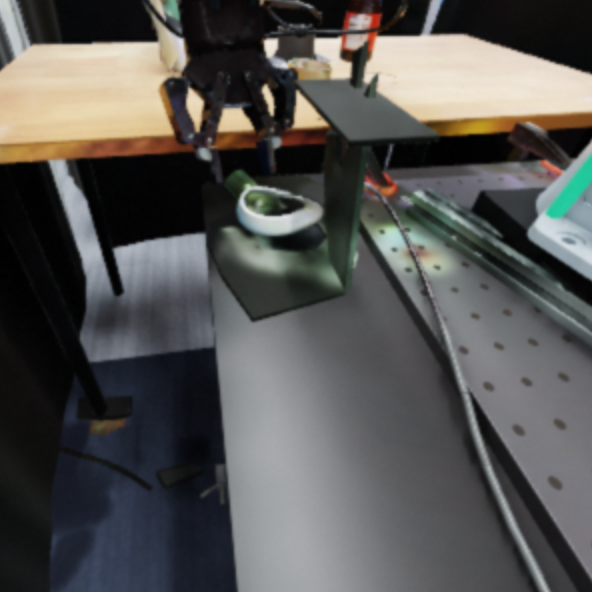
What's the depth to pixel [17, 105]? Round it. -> 46 cm
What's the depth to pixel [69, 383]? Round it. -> 105 cm
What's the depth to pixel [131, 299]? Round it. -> 132 cm
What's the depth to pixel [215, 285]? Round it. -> 30 cm
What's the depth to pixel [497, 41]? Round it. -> 100 cm
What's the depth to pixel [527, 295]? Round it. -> 31 cm
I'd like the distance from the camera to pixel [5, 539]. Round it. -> 65 cm
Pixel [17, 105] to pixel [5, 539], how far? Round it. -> 74 cm
